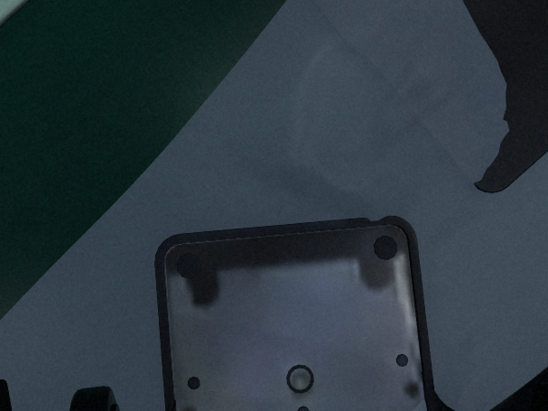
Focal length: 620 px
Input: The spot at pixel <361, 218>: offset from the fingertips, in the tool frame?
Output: 5.2 centimeters right; 5.3 centimeters down; 18.9 centimeters forward
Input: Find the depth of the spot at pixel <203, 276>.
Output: 29.3 centimeters
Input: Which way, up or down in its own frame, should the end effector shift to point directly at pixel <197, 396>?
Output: down
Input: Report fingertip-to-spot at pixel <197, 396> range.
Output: 19.3 centimeters
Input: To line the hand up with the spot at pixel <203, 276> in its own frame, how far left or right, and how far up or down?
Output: 2.3 centimeters left; 7.6 centimeters down
